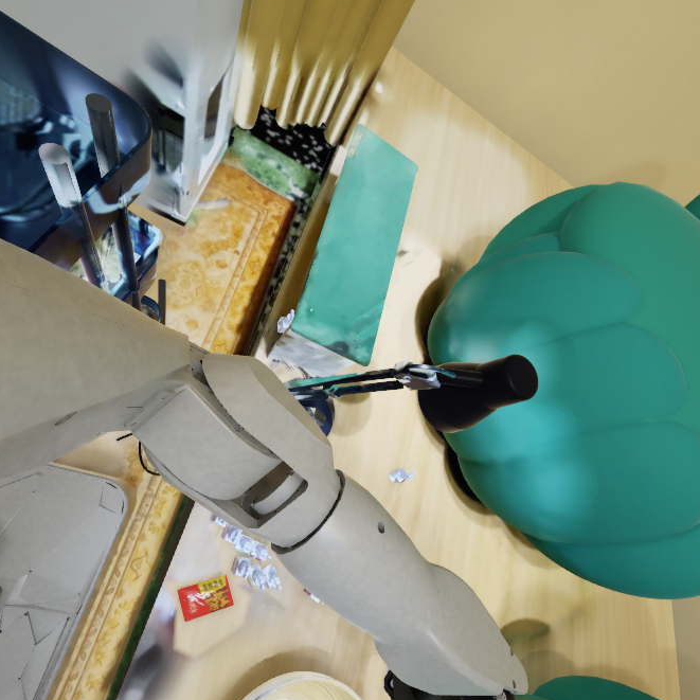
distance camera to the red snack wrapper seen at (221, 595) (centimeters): 59.5
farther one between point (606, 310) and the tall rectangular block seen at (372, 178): tall rectangular block seen at (372, 178)
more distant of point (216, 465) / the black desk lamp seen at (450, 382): black desk lamp seen at (450, 382)
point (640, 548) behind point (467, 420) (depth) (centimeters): 16.4
